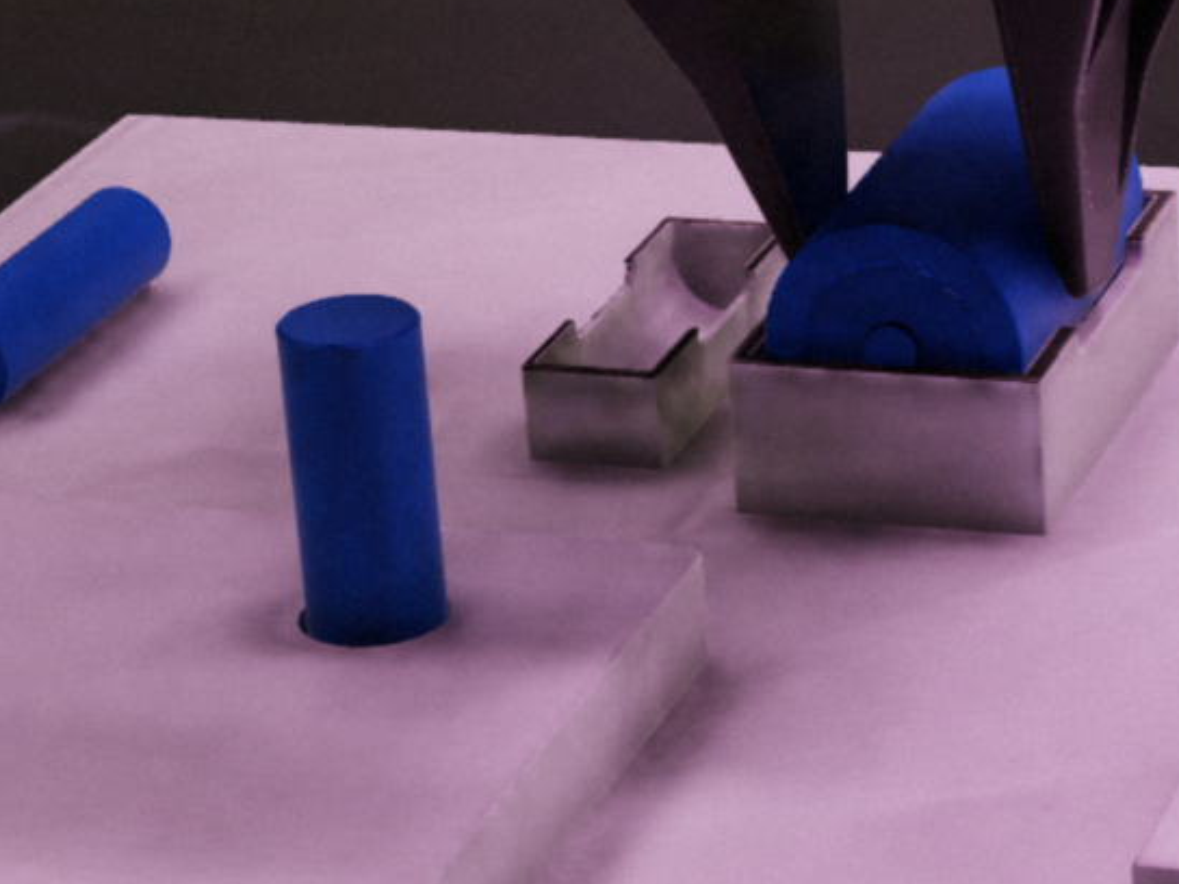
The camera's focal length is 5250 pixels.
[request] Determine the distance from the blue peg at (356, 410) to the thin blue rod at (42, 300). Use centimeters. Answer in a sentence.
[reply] It's about 13 cm.
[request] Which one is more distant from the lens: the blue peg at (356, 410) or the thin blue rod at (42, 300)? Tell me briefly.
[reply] the thin blue rod
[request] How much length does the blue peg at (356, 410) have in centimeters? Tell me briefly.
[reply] Roughly 4 cm at its longest.
